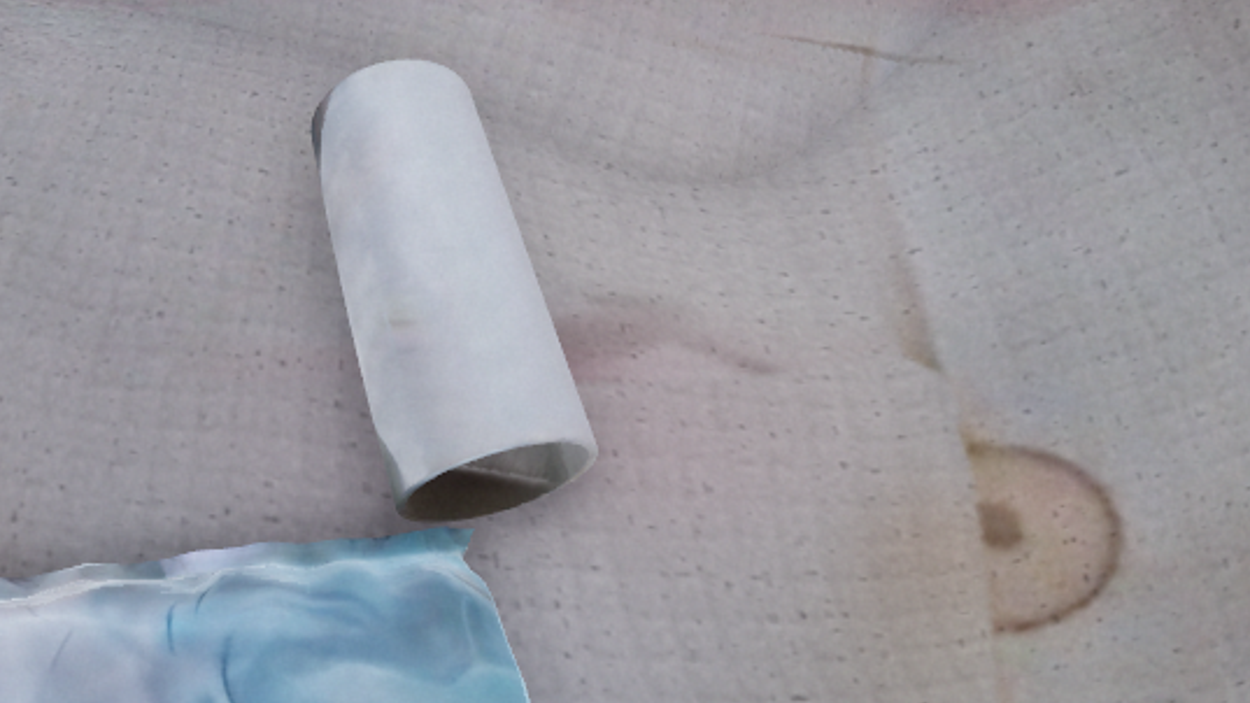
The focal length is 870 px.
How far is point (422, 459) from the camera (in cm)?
15.4
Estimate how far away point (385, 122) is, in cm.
18.7
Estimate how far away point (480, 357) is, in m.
0.160
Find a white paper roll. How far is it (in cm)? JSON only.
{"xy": [431, 396], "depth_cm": 15.7}
